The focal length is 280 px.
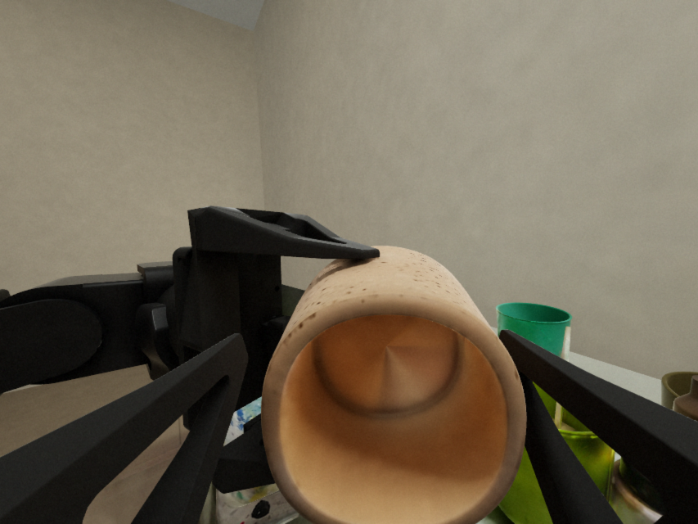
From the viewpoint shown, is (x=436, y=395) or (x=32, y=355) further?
(x=32, y=355)

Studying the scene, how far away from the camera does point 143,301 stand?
0.196 metres

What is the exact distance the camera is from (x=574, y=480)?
7.3cm

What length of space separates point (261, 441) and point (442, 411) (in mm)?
95

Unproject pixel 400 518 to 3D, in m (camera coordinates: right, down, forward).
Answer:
(0.016, 0.079, 0.082)

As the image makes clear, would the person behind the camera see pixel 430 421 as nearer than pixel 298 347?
No

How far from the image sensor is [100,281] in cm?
19.2

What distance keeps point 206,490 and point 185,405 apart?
3.3 centimetres

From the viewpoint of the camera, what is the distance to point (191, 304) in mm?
144

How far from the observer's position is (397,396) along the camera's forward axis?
13.9cm

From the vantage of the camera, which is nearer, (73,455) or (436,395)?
(73,455)

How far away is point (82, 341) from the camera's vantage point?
0.575 ft

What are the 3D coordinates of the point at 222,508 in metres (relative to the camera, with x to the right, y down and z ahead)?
(-0.085, 0.172, 0.197)

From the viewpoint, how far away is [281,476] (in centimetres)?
8.1

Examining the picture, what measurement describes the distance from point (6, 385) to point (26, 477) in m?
0.173

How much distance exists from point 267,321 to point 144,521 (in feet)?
0.387

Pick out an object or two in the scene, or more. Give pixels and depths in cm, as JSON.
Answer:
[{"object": "beige speckled pot", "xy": [342, 374], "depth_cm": 14.2}]

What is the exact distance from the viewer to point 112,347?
0.189 metres
